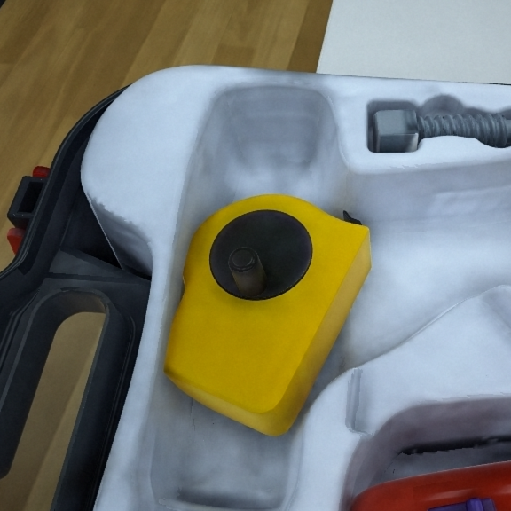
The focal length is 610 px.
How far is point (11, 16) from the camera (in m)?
0.458
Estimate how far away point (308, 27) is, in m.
0.456
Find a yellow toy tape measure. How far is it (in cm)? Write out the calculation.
Pixel: (238, 349)
Opposite edges: (206, 406), (306, 201)
Apparent size = √((306 − 206)² + (406 − 201)²) = 228 px
Real size ≈ 6.6 cm
Depth = focal length × real size ÷ apparent size = 610 × 6.6 ÷ 228 = 17.7 cm
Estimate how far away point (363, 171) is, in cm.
18.3
